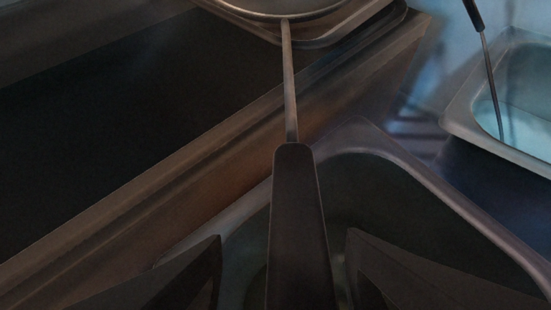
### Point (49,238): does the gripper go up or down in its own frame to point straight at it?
In gripper coordinates, the vertical direction toward point (49,238) is down.

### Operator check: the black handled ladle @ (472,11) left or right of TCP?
Easy: right.

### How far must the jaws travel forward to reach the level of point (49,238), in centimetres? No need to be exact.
4 cm more.

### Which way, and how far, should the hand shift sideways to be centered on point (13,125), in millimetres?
It's 263 mm left.

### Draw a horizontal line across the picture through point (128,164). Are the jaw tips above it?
No.

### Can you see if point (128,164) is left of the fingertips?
Yes.

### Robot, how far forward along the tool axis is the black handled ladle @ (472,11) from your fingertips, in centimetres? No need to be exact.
13 cm in the pointing direction.

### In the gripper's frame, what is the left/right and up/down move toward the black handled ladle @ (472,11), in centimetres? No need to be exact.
It's 13 cm right and 9 cm up in the gripper's frame.

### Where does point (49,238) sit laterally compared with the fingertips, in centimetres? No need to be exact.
It comes to 12 cm left.

